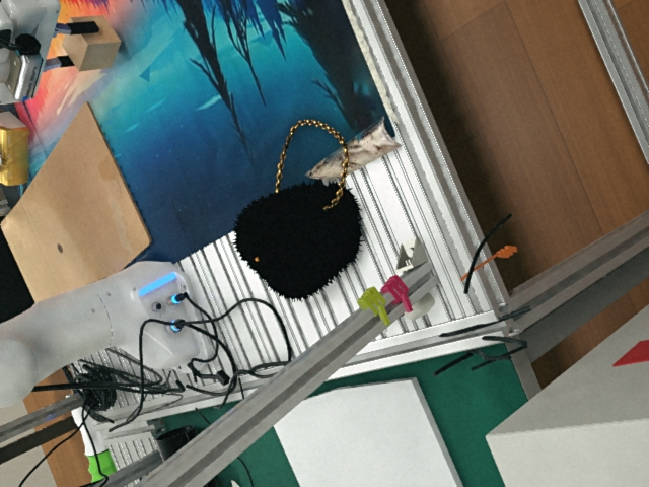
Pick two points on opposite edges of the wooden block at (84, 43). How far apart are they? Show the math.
Real size ≈ 9.7 cm
Edges: (62, 45), (120, 40)
Size in the image = √((120 − 62)² + (45 − 40)²) = 58 px
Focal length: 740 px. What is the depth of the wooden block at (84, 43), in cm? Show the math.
Depth = focal length × real size ÷ size in the image = 740 × 9.7 ÷ 58 = 123.8 cm
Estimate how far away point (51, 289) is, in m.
1.65
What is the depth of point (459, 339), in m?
0.89
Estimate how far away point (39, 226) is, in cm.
160.6
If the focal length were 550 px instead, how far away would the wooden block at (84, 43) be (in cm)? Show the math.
Depth = focal length × real size ÷ size in the image = 550 × 9.7 ÷ 58 = 92.0 cm
